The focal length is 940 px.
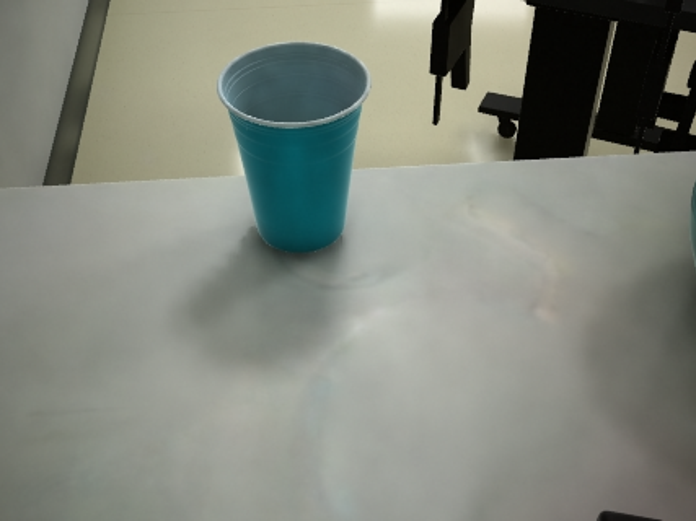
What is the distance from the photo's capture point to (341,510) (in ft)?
1.626

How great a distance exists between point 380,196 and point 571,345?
0.185 meters

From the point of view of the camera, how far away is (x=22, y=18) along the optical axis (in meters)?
1.799

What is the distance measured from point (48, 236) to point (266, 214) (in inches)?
6.33

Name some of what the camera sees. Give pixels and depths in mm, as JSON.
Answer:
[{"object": "blue cup", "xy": [299, 127], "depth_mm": 553}]

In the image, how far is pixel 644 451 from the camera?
52.3 cm

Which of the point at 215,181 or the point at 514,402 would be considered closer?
the point at 514,402

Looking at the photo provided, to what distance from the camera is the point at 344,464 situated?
517 millimetres

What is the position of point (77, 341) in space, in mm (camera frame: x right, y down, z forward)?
(-169, 50, 584)

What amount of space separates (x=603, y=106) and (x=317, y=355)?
161.1cm

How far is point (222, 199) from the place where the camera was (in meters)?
0.685

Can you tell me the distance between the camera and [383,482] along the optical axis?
0.508 meters

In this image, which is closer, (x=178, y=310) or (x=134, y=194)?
(x=178, y=310)

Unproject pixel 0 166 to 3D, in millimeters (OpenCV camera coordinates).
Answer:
(-599, -162, 1612)

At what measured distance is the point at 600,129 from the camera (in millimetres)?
2067

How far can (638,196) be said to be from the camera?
0.686 metres

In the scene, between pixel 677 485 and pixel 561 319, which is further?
pixel 561 319

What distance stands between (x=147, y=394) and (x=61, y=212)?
0.622 feet
